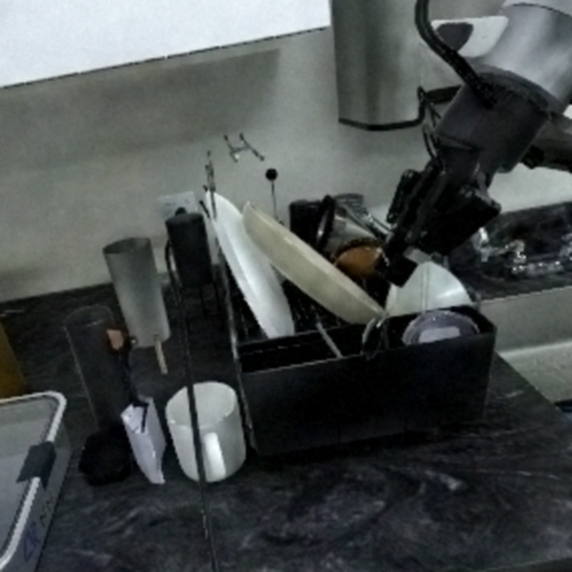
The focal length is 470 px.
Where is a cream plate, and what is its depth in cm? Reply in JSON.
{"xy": [325, 287], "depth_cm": 47.4}
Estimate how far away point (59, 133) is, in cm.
80.8
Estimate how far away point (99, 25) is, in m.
0.47
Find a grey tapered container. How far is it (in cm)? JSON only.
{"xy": [148, 297], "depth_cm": 83.2}
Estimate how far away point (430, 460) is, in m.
0.53
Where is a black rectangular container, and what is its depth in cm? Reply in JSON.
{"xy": [417, 391], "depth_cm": 48.6}
